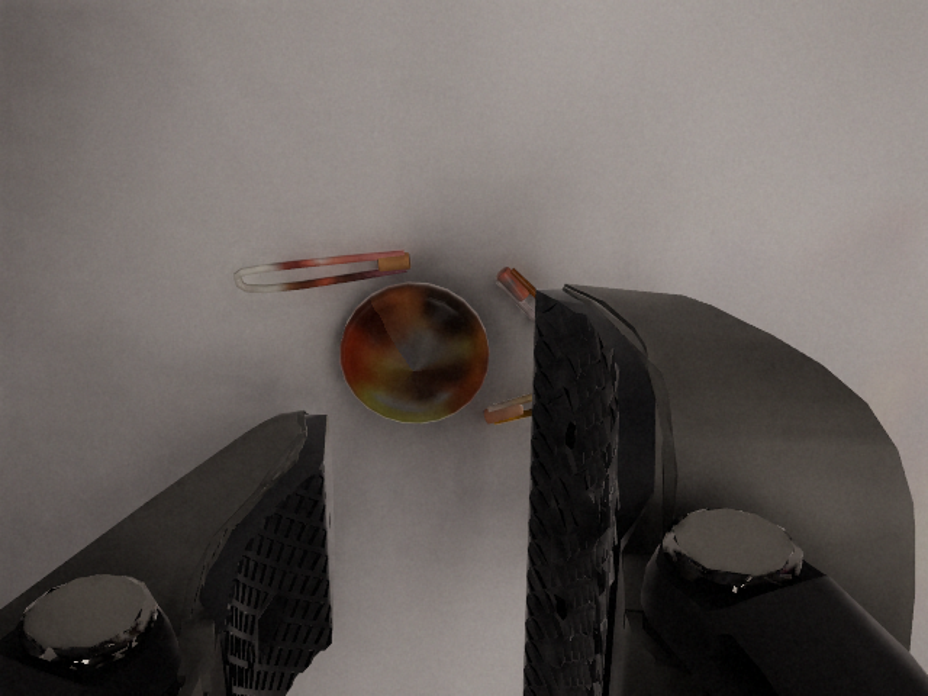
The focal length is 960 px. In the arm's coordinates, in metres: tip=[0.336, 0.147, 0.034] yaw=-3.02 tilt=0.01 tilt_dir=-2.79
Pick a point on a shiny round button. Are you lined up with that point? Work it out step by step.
Shiny round button: at (409, 342)
Going straight down, the gripper lands at: (435, 402)
Gap right in the picture ~ -0.004 m
Gap up in the picture ~ 0.009 m
Picture right, in the arm's axes = (cos(yaw), sin(yaw)) = (cos(-3.02), sin(-3.02)) = (-0.993, -0.121)
Picture up, in the arm's axes = (-sin(yaw), cos(yaw)) = (0.121, -0.993)
Move = gap right * picture right + gap up * picture up = -0.004 * (-0.993, -0.121) + 0.009 * (0.121, -0.993) = (0.005, -0.008) m
Goal = tip + move = (0.336, 0.147) + (0.005, -0.008) = (0.341, 0.139) m
Distance to move = sqrt(0.005**2 + (-0.008)**2) = 0.009 m
Lined up (within 0.02 m)? 0.009 < 0.02, so yes
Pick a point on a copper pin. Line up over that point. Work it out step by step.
Copper pin: at (515, 279)
Going straight down, the gripper lands at: (435, 402)
Gap right in the picture ~ 0.010 m
Gap up in the picture ~ 0.015 m
Picture right, in the arm's axes = (cos(yaw), sin(yaw)) = (cos(-3.02), sin(-3.02)) = (-0.993, -0.121)
Picture up, in the arm's axes = (-sin(yaw), cos(yaw)) = (0.121, -0.993)
Move = gap right * picture right + gap up * picture up = 0.010 * (-0.993, -0.121) + 0.015 * (0.121, -0.993) = (-0.008, -0.016) m
Goal = tip + move = (0.336, 0.147) + (-0.008, -0.016) = (0.328, 0.131) m
Distance to move = sqrt((-0.008)**2 + (-0.016)**2) = 0.018 m
Lined up before the move (within 0.02 m)? 0.018 < 0.02, so yes
